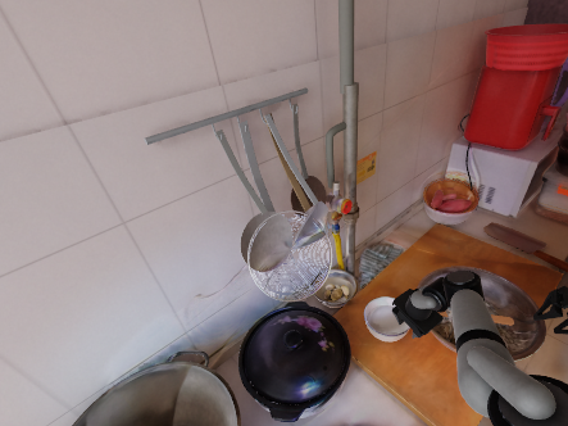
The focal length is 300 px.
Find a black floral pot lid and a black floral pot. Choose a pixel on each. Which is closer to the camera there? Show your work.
Black floral pot lid: at (309, 345), depth ≈ 72.6 cm
Black floral pot: at (282, 412), depth ≈ 64.5 cm
Depths: 64.5 < 72.6
Closer to the camera: black floral pot
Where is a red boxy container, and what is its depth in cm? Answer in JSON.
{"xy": [508, 125], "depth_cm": 113.3}
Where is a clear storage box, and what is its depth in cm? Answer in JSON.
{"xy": [562, 202], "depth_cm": 116.0}
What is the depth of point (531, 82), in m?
1.032
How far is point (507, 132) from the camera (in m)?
1.147
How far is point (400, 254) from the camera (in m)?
1.142
